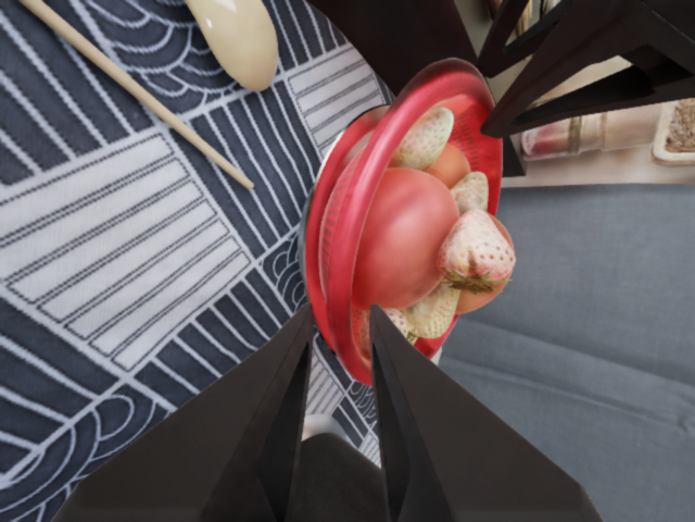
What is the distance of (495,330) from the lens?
13.33 inches

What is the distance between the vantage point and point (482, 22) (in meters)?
0.181

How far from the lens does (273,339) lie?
7.4 centimetres

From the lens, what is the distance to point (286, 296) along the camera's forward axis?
0.575ft

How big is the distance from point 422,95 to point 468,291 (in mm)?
126

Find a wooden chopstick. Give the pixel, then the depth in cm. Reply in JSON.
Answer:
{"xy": [61, 25], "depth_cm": 8.8}

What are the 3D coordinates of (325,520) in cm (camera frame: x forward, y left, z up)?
(14.1, 1.2, -13.7)

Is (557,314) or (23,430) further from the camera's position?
(557,314)

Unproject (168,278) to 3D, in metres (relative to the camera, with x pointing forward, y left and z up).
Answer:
(0.124, 0.083, -0.008)

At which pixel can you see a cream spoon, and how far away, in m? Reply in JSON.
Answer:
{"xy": [232, 33], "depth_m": 0.115}

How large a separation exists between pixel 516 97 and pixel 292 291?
15.7 cm

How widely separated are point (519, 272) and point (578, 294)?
5.9 centimetres

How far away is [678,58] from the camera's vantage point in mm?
84

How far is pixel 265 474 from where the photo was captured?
0.076 m

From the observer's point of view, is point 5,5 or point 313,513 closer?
point 5,5

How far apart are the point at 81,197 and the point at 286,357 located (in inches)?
4.02

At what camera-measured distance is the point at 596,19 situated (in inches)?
3.10

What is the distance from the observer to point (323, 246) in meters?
0.132

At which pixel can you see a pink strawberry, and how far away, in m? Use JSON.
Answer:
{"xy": [462, 260], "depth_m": 0.114}

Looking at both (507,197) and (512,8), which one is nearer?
(512,8)
